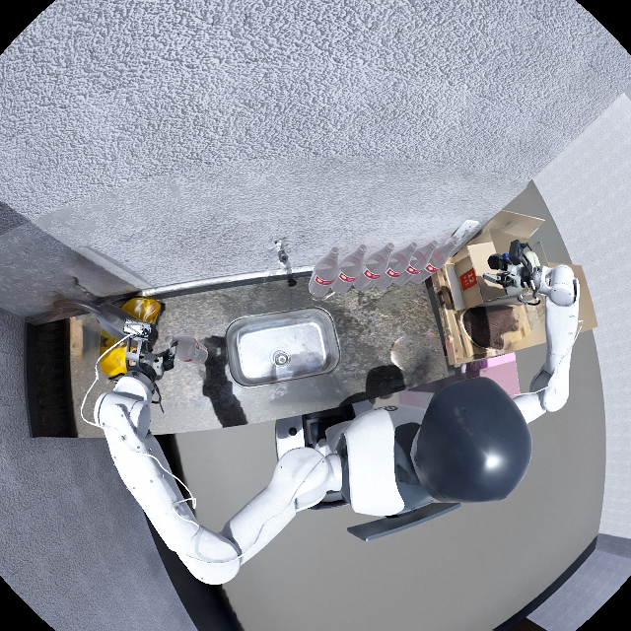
Question: For a two-finger grasp, how wide is the steel sink located at (256, 363)?
A) 283 millimetres
B) 61 millimetres
C) 28 millimetres
D) 131 millimetres
Answer: A) 283 millimetres

Question: Identify the one closer to the camera: the steel sink located at (256, 363) or the soda bottle located at (343, 281).
A) the steel sink
B) the soda bottle
Answer: B) the soda bottle

Question: Can you estimate how long the steel sink located at (256, 363) is?
A) 436 millimetres
B) 784 millimetres
Answer: A) 436 millimetres

